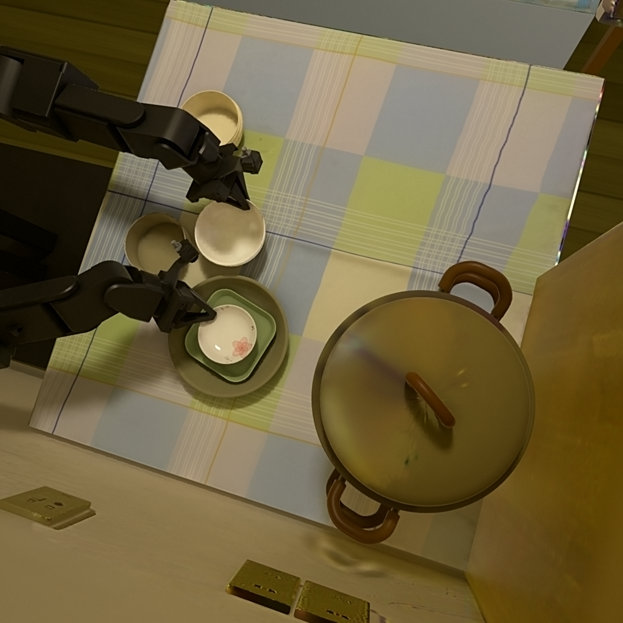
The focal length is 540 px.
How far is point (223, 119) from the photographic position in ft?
3.30

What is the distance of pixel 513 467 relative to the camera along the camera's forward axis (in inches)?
25.99

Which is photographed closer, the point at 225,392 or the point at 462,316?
the point at 462,316

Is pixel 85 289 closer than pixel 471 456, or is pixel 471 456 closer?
pixel 471 456

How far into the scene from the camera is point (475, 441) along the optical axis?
24.22 inches

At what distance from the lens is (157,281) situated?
0.82 metres

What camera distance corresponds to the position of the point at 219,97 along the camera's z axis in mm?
975

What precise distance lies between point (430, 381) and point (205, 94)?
673 millimetres

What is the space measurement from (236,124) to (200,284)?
0.31m

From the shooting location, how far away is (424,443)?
24.35 inches

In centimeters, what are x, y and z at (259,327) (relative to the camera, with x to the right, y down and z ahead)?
(-9.2, 2.8, 94.1)

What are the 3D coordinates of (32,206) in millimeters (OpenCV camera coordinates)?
(-819, -308, 1580)

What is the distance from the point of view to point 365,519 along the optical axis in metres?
0.72

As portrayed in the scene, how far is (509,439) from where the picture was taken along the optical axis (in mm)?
621

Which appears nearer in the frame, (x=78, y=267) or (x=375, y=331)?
(x=375, y=331)

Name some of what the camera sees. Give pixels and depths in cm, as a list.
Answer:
- steamer [391, 523]: 68.0 cm
- white bowl [243, 239]: 96.3 cm
- small white floral saucer [234, 320]: 92.4 cm
- cookware [450, 439]: 61.6 cm

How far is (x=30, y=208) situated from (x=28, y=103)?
850 millimetres

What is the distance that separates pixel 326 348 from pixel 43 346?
1.12m
